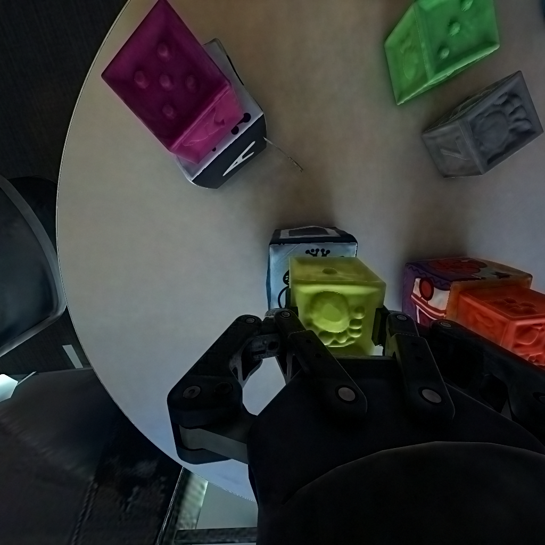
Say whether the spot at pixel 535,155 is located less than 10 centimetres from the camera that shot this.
No.
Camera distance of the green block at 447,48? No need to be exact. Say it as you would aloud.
Eighteen centimetres.
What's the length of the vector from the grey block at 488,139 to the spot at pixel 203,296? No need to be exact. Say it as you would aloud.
Thirty-four centimetres.
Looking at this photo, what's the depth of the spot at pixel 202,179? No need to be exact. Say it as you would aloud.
Twenty centimetres.
